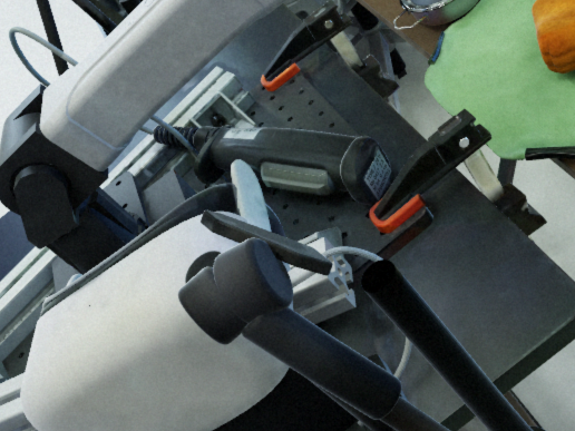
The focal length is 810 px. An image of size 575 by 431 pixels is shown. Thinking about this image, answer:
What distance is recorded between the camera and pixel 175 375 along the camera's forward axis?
445mm

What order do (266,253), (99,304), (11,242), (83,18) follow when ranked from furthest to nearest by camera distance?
1. (83,18)
2. (11,242)
3. (99,304)
4. (266,253)

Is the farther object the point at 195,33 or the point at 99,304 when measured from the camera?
the point at 195,33

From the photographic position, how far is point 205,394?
0.46 meters

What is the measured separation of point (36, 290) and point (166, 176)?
0.519 ft

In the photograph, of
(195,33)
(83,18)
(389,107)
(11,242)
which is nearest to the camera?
(195,33)

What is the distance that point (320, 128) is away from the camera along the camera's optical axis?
726 mm

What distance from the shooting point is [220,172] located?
0.72 metres

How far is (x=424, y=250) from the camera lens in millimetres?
584

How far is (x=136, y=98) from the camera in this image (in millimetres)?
582

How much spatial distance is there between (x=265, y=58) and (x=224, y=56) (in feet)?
0.24

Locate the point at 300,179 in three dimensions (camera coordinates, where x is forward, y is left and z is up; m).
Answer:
(0.638, -0.010, 0.028)

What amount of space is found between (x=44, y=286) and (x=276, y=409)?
35.3cm

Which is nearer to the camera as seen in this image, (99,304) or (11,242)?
(99,304)

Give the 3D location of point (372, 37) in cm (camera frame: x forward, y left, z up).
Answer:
(192.0, -20.4, 42.7)

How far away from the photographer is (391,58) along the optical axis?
198.2 cm

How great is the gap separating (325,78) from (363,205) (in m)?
0.21

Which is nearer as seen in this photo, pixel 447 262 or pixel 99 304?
pixel 99 304

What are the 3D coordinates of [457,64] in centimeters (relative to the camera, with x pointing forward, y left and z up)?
(81.5, -17.4, 15.5)

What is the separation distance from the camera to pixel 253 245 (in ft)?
1.06

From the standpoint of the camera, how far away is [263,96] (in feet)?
2.67

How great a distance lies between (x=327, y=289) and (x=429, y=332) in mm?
271

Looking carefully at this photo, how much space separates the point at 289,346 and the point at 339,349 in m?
0.02
